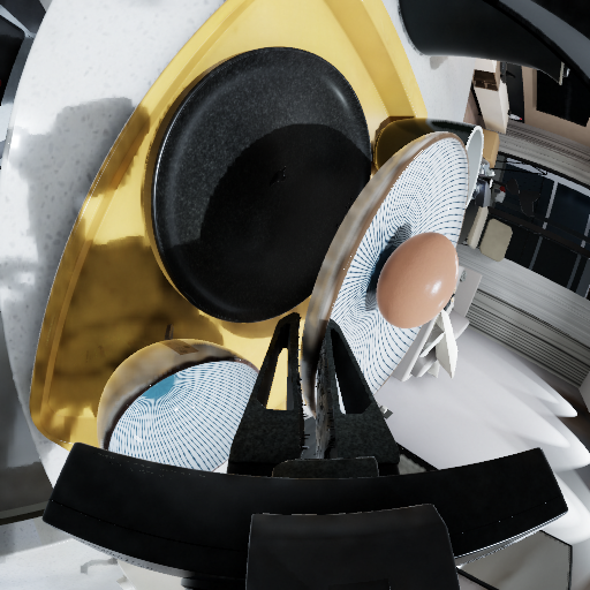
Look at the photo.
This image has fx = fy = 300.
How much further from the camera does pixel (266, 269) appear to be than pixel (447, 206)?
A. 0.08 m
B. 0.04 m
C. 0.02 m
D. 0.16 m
B
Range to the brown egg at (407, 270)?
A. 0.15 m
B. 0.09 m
A
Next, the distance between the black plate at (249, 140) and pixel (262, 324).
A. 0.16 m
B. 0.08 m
A
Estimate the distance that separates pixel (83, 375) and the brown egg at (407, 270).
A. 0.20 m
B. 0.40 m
A
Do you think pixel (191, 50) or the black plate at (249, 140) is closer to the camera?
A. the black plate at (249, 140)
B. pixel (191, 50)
B
